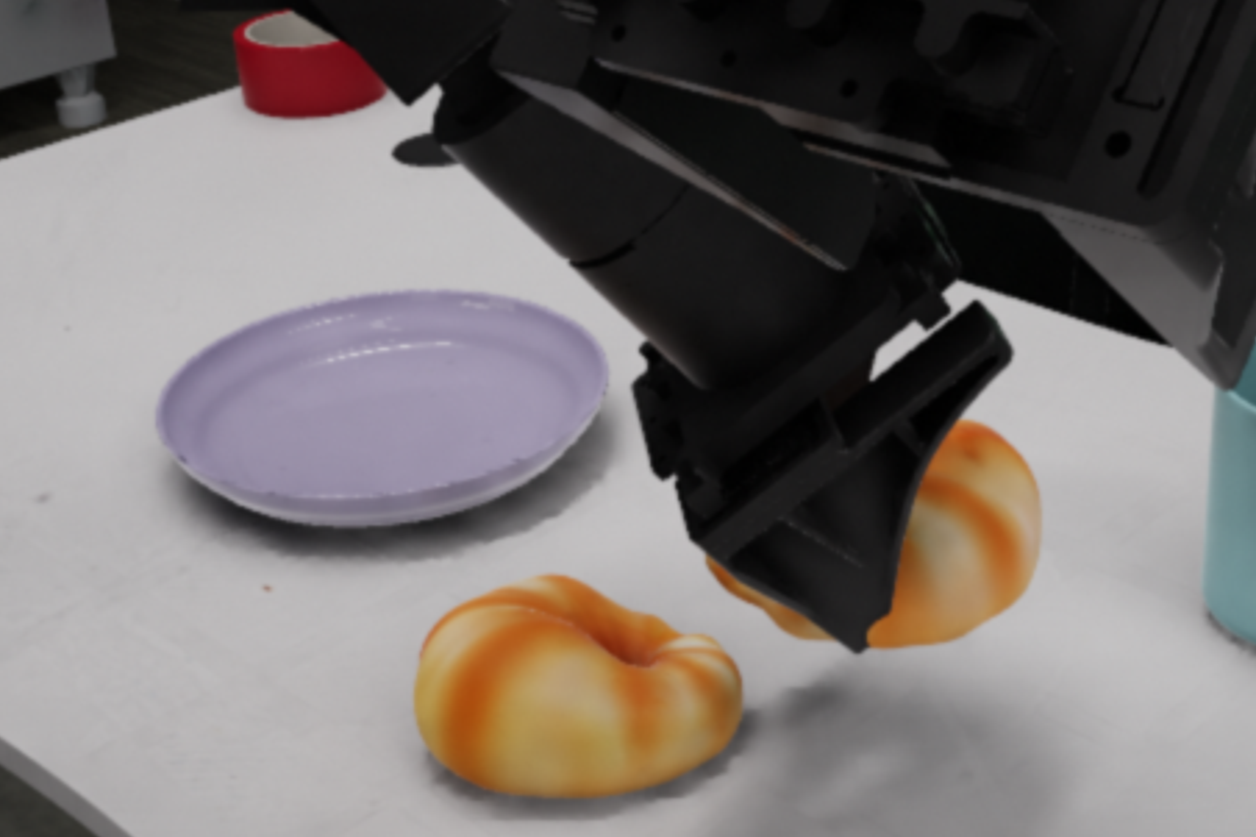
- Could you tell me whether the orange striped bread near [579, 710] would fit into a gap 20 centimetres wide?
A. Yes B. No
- A.
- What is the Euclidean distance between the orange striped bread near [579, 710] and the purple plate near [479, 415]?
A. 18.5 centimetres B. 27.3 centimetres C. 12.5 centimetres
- B.
